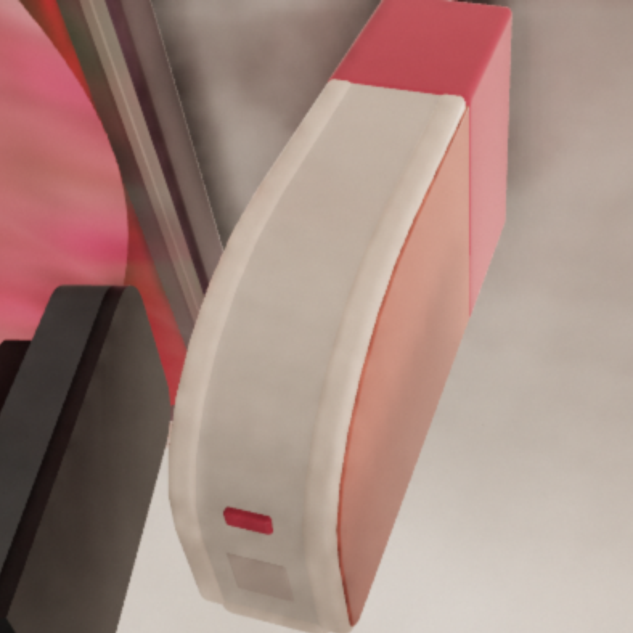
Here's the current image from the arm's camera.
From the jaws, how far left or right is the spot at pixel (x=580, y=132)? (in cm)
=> 2.2 right
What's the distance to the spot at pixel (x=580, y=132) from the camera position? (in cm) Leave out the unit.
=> 13.4
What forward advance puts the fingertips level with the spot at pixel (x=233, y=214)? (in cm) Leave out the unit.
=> 4.6
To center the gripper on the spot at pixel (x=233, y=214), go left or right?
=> left
